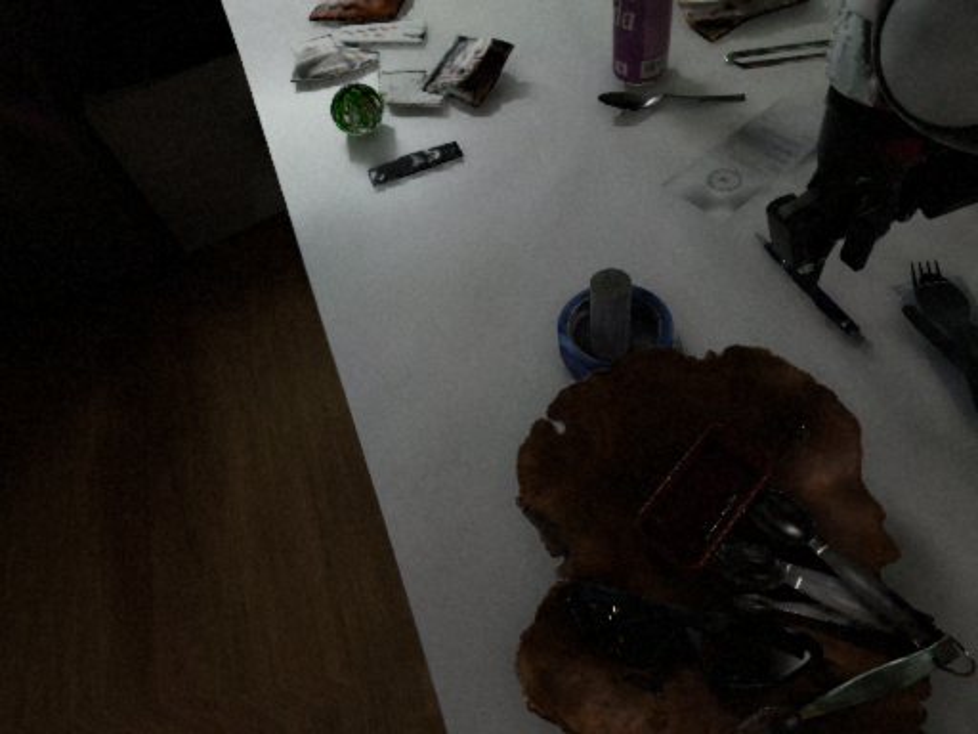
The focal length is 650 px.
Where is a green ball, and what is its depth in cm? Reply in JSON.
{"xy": [360, 109], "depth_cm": 76.5}
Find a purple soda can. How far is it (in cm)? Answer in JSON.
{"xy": [631, 18], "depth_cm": 71.1}
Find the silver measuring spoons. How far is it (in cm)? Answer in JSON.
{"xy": [850, 606], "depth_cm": 38.2}
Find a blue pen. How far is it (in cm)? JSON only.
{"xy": [839, 322], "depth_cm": 54.0}
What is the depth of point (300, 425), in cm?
146.7
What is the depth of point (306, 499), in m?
1.358
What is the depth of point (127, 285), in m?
1.783
